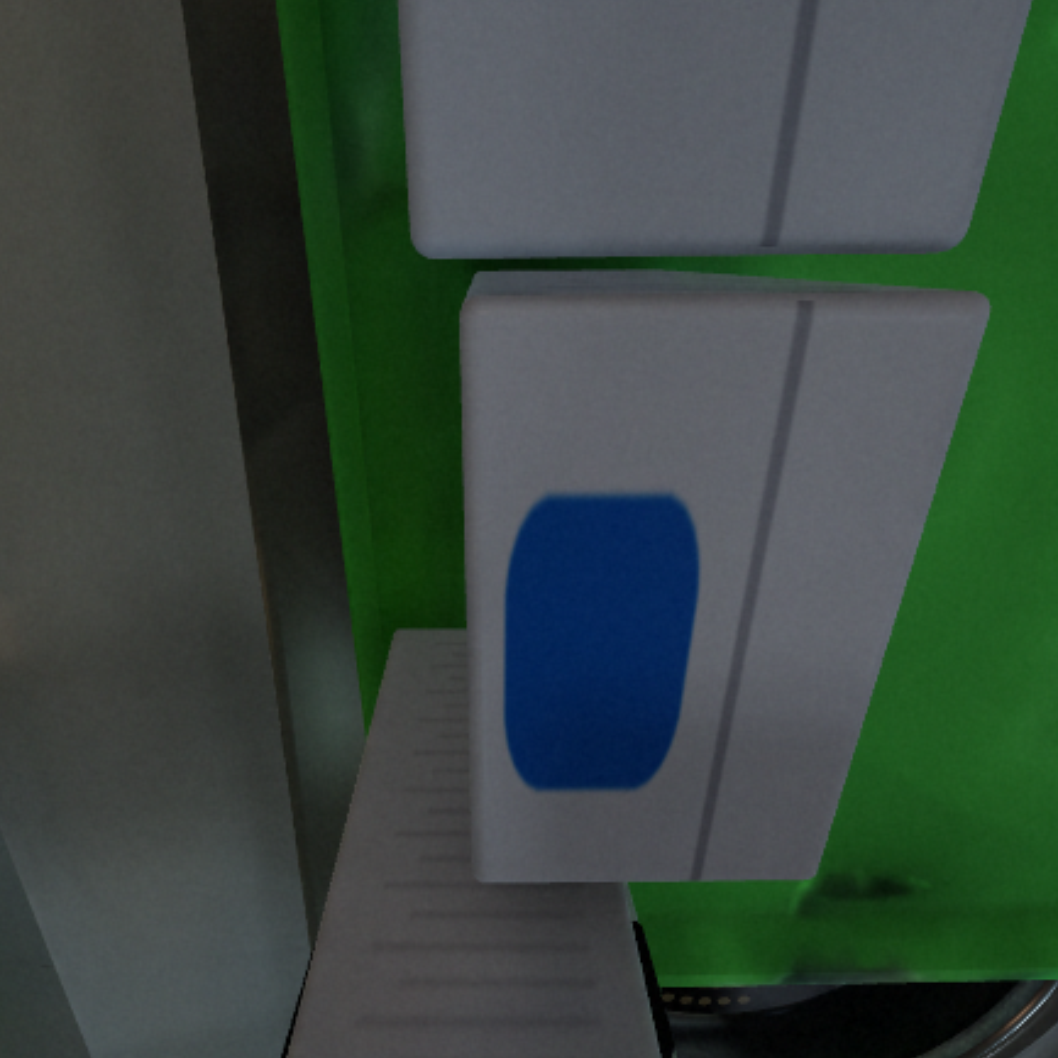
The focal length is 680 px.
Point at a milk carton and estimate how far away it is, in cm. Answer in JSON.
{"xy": [621, 599], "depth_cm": 6.1}
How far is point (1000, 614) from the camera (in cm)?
17.9
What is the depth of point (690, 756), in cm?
6.9
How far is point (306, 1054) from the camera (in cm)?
7.1
